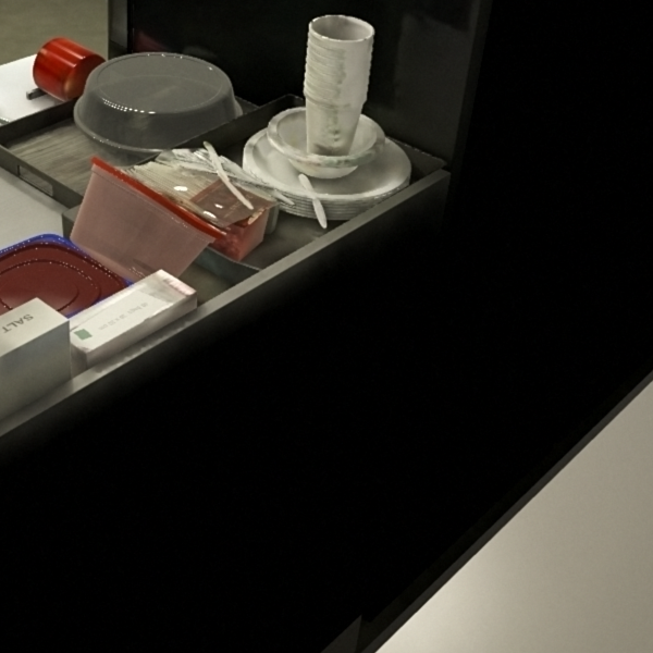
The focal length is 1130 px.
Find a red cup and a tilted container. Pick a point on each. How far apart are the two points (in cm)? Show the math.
Red cup: at (63, 69), depth: about 174.4 cm
Tilted container: at (136, 251), depth: about 125.5 cm
Gap in the image plane: about 32.6 cm
Depth gap = 174.4 - 125.5 = 48.9 cm
Straight-line distance = sqrt(gap in the image plane^2 + depth gap^2) = sqrt(32.6^2 + 48.9^2) = 58.8 cm
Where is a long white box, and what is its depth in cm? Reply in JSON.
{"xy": [115, 325], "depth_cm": 115.8}
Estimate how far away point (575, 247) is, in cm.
207.2
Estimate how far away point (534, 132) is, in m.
1.719
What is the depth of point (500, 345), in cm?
199.6
